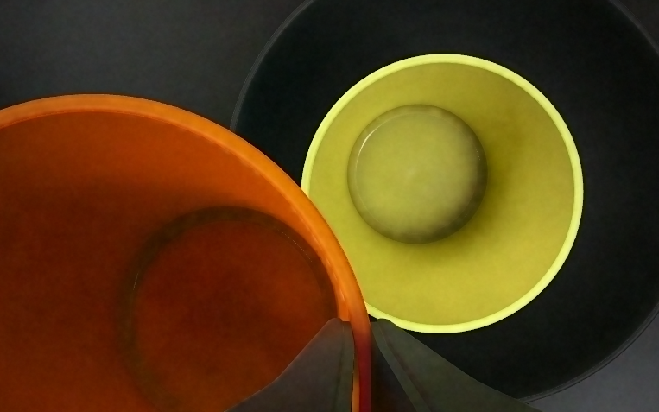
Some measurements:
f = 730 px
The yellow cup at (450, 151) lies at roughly 28.1 cm from the camera.
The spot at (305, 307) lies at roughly 17.5 cm from the camera.
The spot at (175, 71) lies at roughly 35.0 cm from the camera.
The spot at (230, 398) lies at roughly 17.7 cm from the camera.
